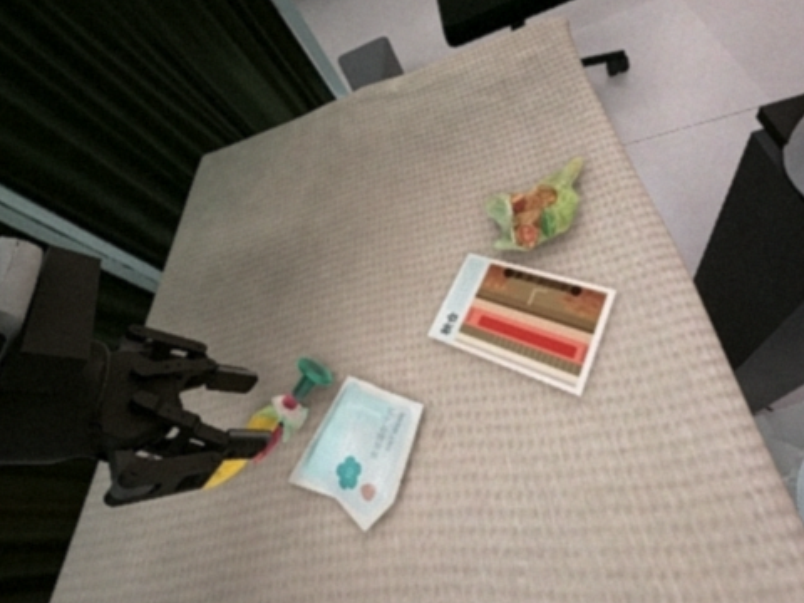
- For my lab report, what is the width of the card? Reply in plain English.
- It measures about 9.0 centimetres.
- I need the length of the card. Reply in plain English.
- About 13.8 centimetres, I think.
- distance from camera to the white green packet at [362, 443]? Reply in plain English.
- The camera is 32.8 centimetres from the white green packet at [362, 443].
- Camera distance of the card? Reply in plain English.
- 33.3 centimetres or so.
